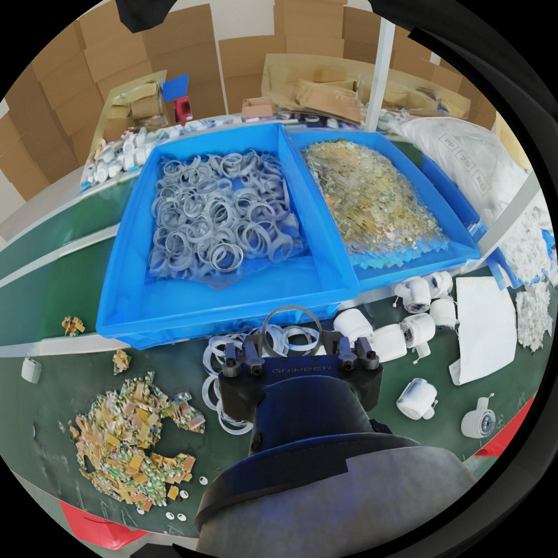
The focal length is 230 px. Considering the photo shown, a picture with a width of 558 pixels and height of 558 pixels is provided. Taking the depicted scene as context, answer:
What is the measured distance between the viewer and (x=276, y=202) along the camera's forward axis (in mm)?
524

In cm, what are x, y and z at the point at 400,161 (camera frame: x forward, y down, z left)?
(60.8, -38.7, -40.1)

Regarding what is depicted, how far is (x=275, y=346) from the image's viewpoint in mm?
352

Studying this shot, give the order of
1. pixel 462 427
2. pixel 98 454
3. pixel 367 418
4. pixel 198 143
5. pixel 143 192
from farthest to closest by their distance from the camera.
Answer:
pixel 198 143, pixel 143 192, pixel 462 427, pixel 98 454, pixel 367 418

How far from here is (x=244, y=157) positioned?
648 millimetres

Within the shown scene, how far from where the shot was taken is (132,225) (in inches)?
16.72

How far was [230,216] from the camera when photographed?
485mm

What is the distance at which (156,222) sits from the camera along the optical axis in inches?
19.97

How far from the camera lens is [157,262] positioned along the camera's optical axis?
45.6cm

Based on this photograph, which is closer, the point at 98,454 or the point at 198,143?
the point at 98,454

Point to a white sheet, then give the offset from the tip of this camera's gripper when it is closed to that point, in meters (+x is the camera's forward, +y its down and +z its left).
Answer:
(489, 305), offset (0.170, 0.012, -0.525)

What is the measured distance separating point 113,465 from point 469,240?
89.3cm

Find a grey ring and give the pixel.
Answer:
(272,352)

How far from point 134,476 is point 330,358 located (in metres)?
0.43

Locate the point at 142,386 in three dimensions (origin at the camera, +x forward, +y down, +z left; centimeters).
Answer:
(34.6, 20.4, 25.9)

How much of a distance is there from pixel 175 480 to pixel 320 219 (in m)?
0.53

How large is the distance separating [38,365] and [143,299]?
40.4 cm

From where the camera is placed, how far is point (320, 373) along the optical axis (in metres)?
0.11

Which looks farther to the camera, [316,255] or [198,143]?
[198,143]
